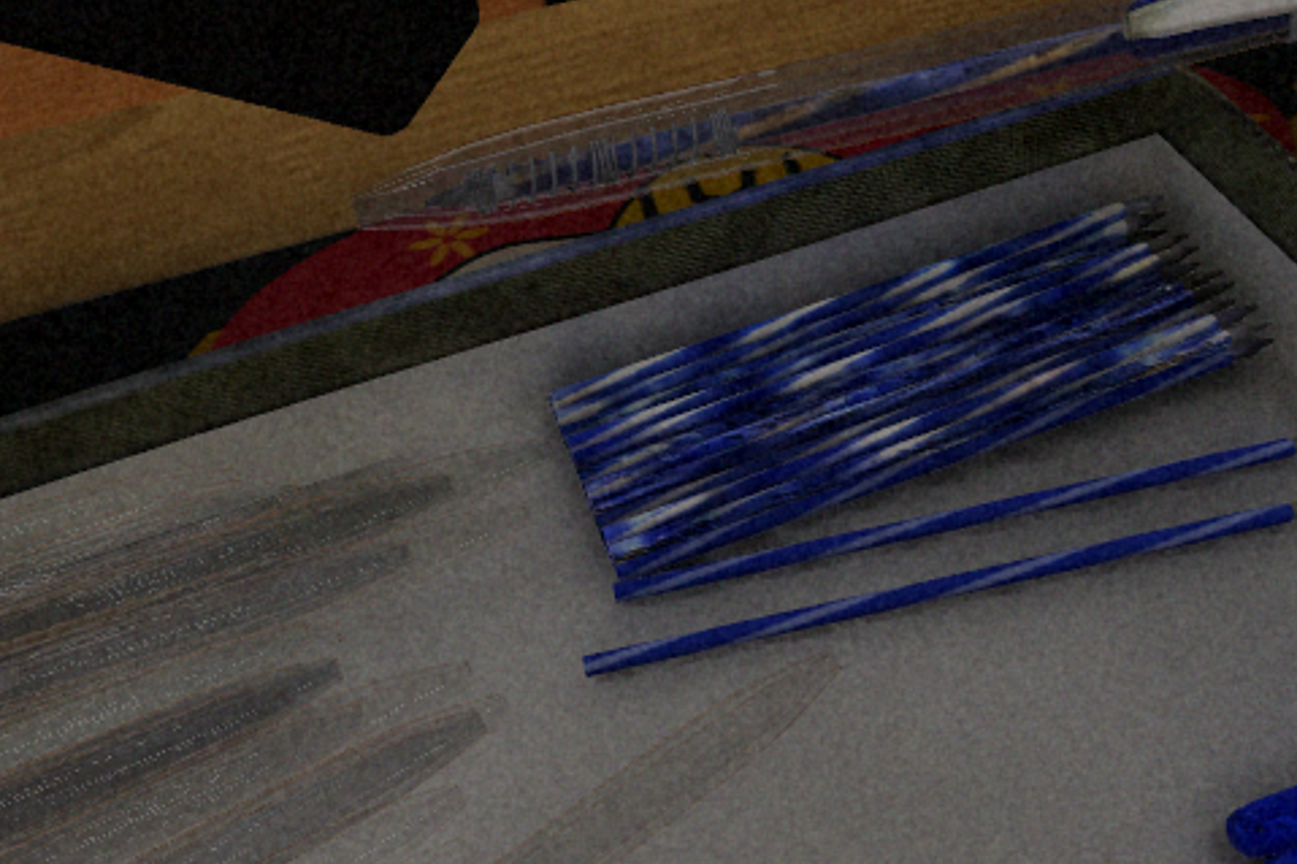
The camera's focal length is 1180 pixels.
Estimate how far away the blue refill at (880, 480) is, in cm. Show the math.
True size ≈ 11.6 cm
Endpoints: (617, 574), (1272, 342)
Apparent size = √((1272 − 617)² + (574 − 342)²) = 695 px
Depth = focal length × true size / apparent size = 1180 × 11.6 / 695 = 19.7 cm
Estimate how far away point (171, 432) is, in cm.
18.7
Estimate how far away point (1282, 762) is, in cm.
15.7
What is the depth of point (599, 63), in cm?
28.1
